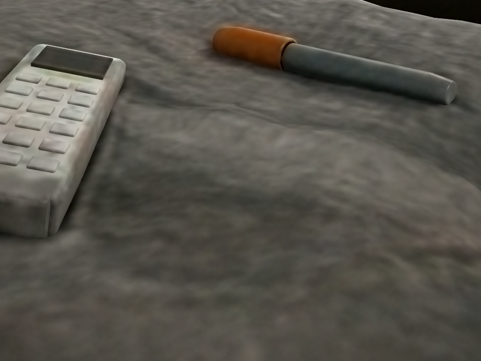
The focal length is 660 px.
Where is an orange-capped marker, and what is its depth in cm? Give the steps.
Position in the image: (305, 55)
Endpoints: (365, 86), (371, 59)
Apparent size = sqrt((371 - 365)^2 + (86 - 59)^2) = 28 px
True size: about 1.4 cm
Depth = focal length * true size / apparent size = 660 * 1.4 / 28 = 33.0 cm
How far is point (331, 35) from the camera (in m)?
0.388
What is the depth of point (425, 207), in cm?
23.8
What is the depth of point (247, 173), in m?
0.258
